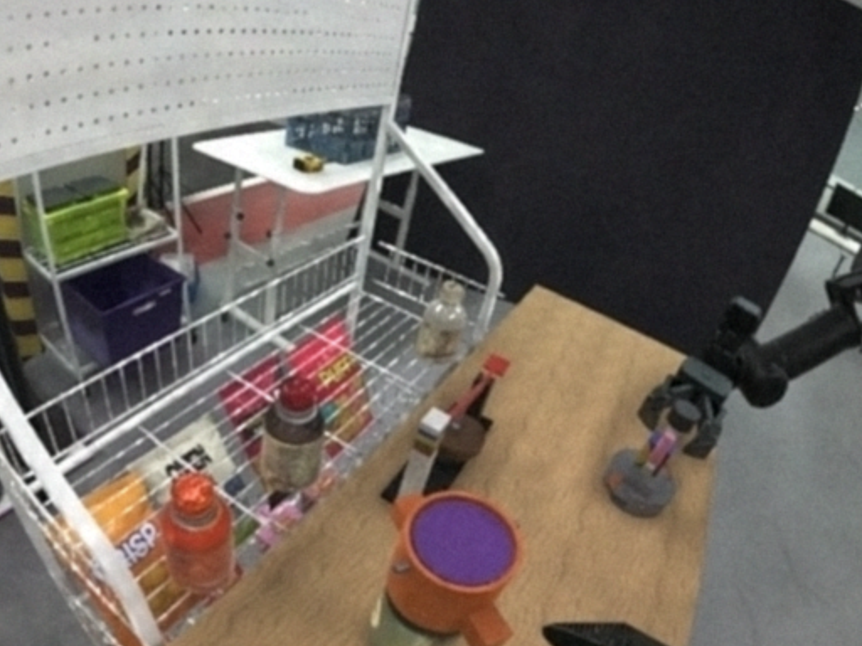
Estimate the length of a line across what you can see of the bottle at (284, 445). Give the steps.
Physical size ≈ 6.4 cm
Endpoints: (262, 443), (322, 450)
Apparent size = √((322 - 262)² + (450 - 443)²) = 60 px
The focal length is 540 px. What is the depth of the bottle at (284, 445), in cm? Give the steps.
Distance = focal length · physical size / apparent size = 540 · 6.4 / 60 = 57.6 cm
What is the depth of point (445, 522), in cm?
31.2
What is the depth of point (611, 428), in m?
0.660
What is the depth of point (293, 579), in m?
0.413
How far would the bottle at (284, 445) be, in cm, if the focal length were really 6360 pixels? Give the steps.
Distance = focal length · physical size / apparent size = 6360 · 6.4 / 60 = 678.4 cm
